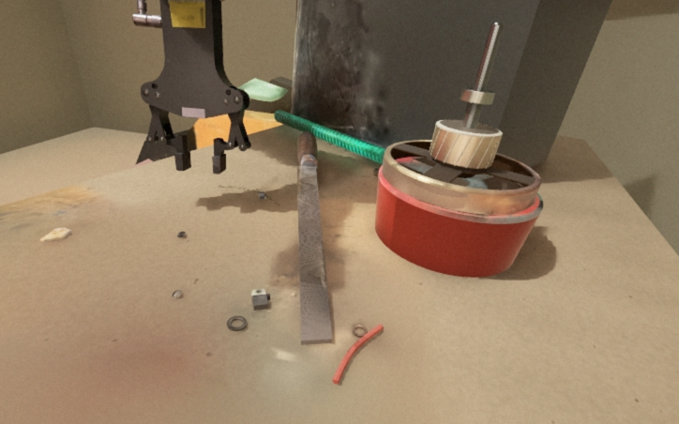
[request] Is the distance from the camera to the red cylindrical housing seen at (477,237) smaller than the distance from the camera to the point at (407,128)?
[reply] yes
[request] For this image, is the flat metal file seen at (311,264) less than 0.5 metres away from the camera?
[reply] yes
[request] Which one is deeper in the image, the point at (304,8) or the green ribbed hose seen at (373,151)?
[reply] the point at (304,8)
[request] So how far away from us is the spoked wheel seen at (469,141) in this picture?
[reply] 0.272 metres
